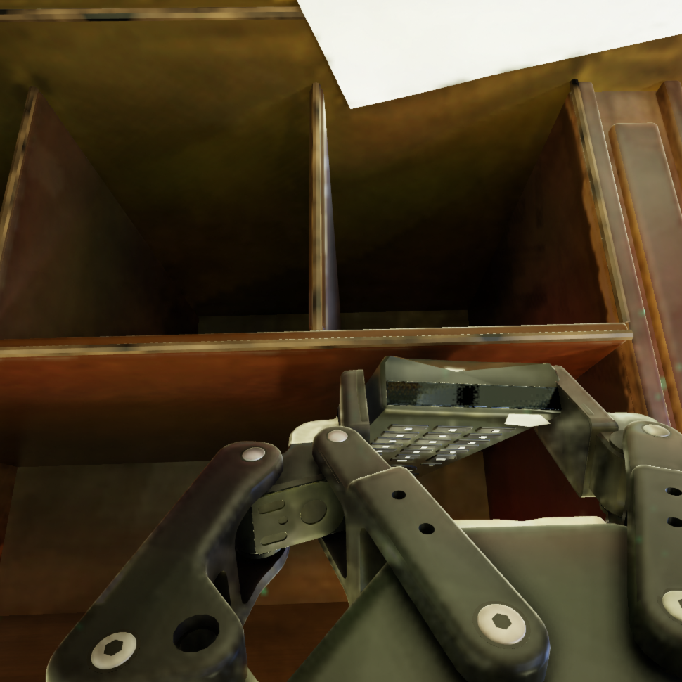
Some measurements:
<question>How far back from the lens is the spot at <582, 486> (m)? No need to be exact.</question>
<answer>It's roughly 0.13 m from the lens.</answer>
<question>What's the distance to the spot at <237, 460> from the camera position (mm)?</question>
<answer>115 mm or so.</answer>
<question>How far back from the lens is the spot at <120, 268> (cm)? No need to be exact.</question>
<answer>Depth: 31 cm.</answer>
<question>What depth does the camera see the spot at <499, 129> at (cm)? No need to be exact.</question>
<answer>Depth: 26 cm.</answer>
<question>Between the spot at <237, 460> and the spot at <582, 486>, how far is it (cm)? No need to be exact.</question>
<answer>Roughly 8 cm in a straight line.</answer>
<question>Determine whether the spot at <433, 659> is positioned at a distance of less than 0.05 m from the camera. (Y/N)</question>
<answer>N</answer>
